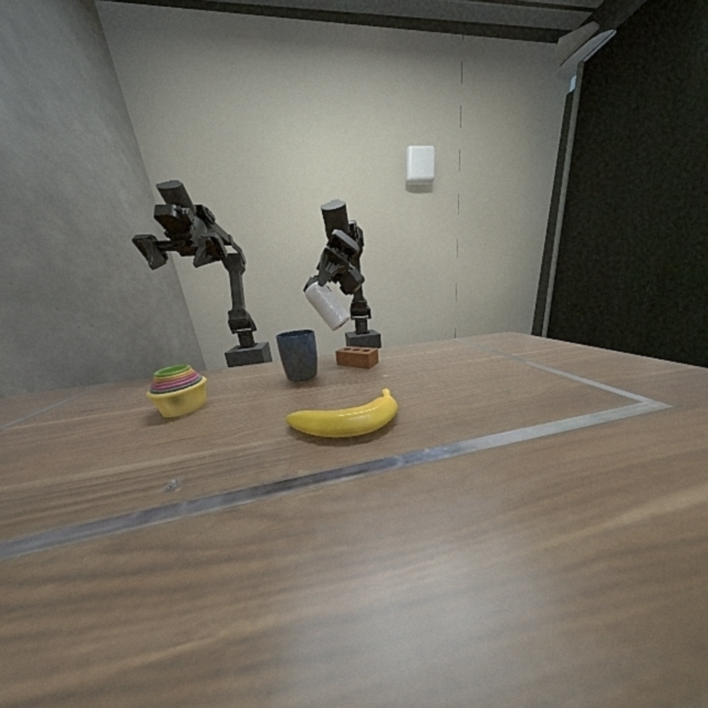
**what's the real distance the yellow toy banana @ (320, 419) to the brown block @ (356, 360)
(Unit: centimetres) Reply in plain English.**
Straight-line distance, the yellow toy banana @ (320, 419) to the brown block @ (356, 360): 26.5 cm.

**From the camera, how far is the yellow toy banana @ (320, 419) in centimetres? Answer in a sentence.**
The distance between the lens and the yellow toy banana @ (320, 419) is 27.1 cm.

**If I drew a straight line from the spot at pixel (65, 314) to the dark blue cup @ (291, 344), how long would it be in centimetres? Answer in a sentence.**
The direct distance between the spot at pixel (65, 314) and the dark blue cup @ (291, 344) works out to 87.8 cm.

**camera to the dark blue cup @ (291, 344) distance pls
(Unit: centimetres) Answer in a sentence.**
The dark blue cup @ (291, 344) lies at roughly 43.3 cm from the camera.

**What depth does the camera see the spot at pixel (72, 373) at in centimetres? Answer in a sentence.**
Looking through the camera, the spot at pixel (72, 373) is about 69.8 cm away.

**How much farther from the viewer is the brown block @ (356, 360) than the spot at pixel (425, 705) in centimetres? Answer in a sentence.**
The distance from the camera to the brown block @ (356, 360) minus the distance to the spot at pixel (425, 705) comes out to 42.7 cm.

**camera to the spot at pixel (143, 187) distance pls
(Unit: centimetres) Answer in a sentence.**
The spot at pixel (143, 187) lies at roughly 111.1 cm from the camera.

**I need to know: is the spot at pixel (573, 519) nearer the camera than the spot at pixel (200, 211) is? True or false?**
true

